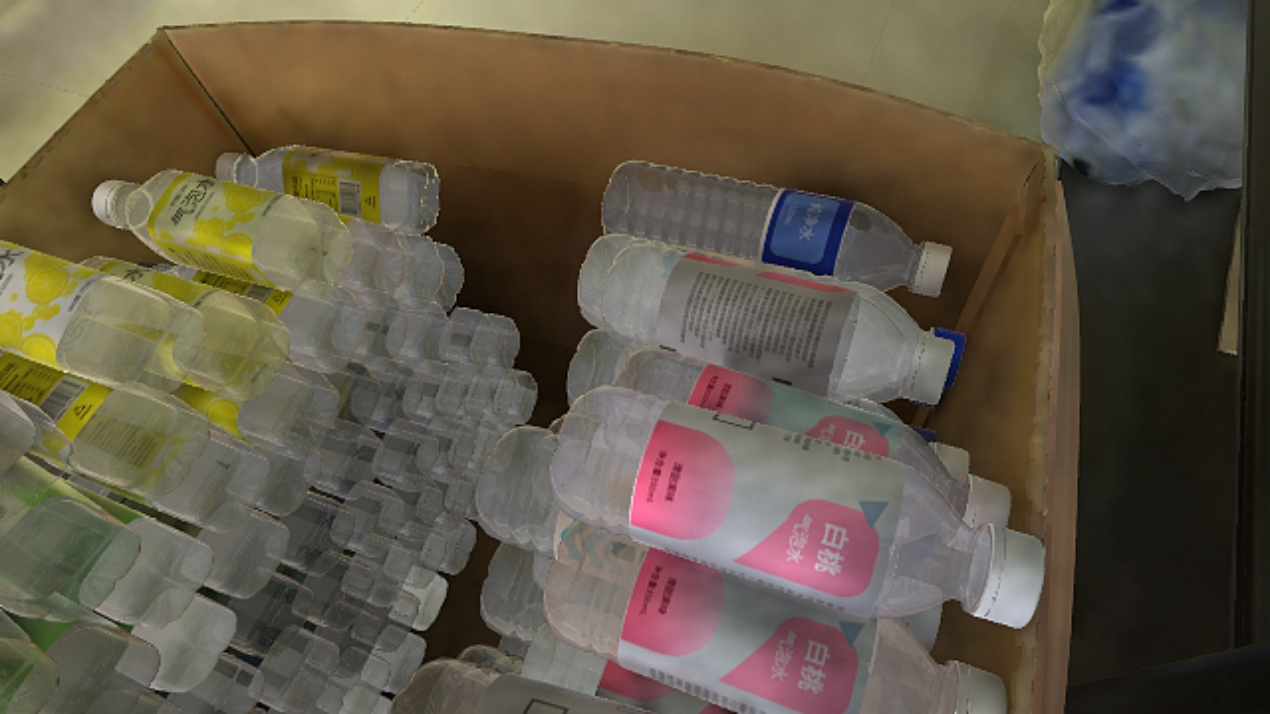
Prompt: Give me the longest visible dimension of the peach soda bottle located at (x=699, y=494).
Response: 0.154 metres, roughly.

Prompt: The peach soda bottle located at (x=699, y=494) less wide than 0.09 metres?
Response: Yes

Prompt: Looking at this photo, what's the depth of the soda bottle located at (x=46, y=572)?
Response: Estimated at 0.330 metres.

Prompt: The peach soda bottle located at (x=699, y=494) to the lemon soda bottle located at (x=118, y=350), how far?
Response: Estimated: 0.291 metres.

